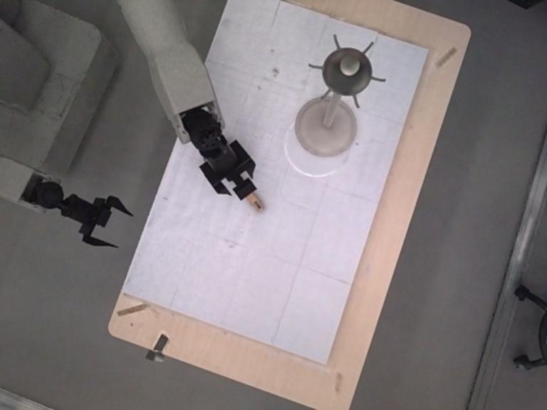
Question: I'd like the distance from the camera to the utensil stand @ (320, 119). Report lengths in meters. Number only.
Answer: 1.26

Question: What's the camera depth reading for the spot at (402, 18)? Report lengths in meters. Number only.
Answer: 1.32

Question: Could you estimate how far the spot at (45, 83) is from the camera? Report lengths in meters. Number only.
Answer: 1.67

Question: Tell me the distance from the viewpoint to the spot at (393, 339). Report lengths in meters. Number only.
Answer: 1.85

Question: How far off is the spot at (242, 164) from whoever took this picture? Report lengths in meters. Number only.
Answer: 1.15

